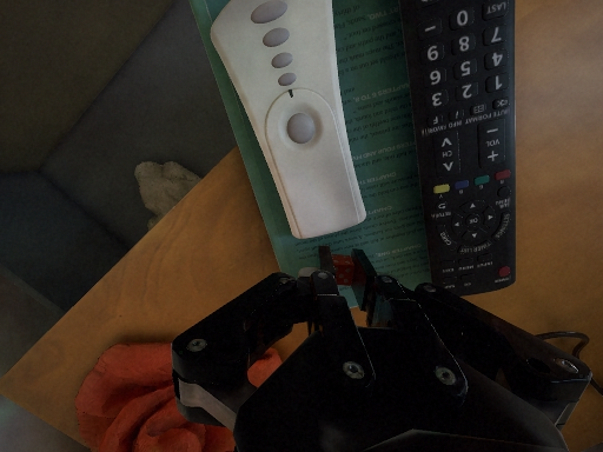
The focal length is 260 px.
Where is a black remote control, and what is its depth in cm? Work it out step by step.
Pixel: (446, 61)
Opposite edges: (416, 148), (515, 148)
Span in pixels = 515 - 416 = 99 px
Physical span ≈ 5.2 cm
Distance = focal length × physical span / span in pixels = 260 × 5.2 / 99 = 13.7 cm
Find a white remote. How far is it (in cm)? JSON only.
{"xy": [291, 35], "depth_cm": 11.9}
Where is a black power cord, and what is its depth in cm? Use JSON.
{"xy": [564, 334], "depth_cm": 20.2}
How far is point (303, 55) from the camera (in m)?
0.121
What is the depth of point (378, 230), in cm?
18.3
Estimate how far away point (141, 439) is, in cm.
20.4
